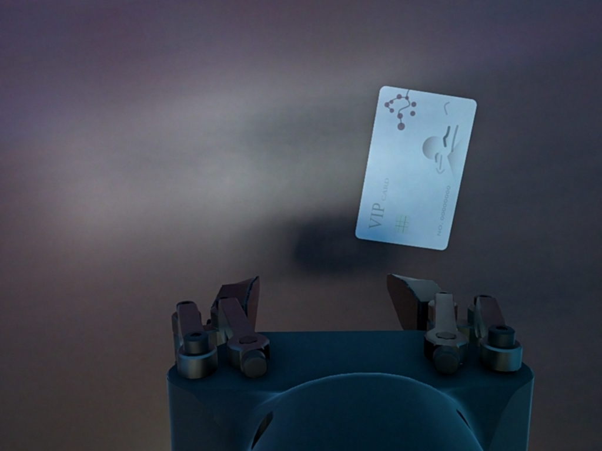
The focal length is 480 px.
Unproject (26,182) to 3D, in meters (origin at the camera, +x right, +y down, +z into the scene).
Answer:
(-0.154, -0.024, 0.269)

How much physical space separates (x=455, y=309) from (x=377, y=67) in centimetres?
14.9

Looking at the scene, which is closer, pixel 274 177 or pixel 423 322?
pixel 423 322

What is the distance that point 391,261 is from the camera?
281 millimetres

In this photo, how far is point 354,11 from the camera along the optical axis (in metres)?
0.254

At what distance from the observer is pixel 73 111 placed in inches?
10.30

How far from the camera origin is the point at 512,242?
0.918ft

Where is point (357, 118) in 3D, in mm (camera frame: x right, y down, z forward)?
(31, -59, 265)

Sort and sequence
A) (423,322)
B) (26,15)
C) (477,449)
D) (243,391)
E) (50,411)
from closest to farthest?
(477,449), (243,391), (423,322), (26,15), (50,411)

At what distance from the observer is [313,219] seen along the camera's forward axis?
0.903 ft

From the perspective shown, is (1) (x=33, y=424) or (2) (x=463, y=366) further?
(1) (x=33, y=424)

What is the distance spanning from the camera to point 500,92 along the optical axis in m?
0.263

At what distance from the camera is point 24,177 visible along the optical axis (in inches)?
10.55

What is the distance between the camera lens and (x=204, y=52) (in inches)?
10.12

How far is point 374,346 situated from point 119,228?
190mm

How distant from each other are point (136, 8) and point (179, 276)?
0.148 m

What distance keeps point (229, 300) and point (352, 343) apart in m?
0.043
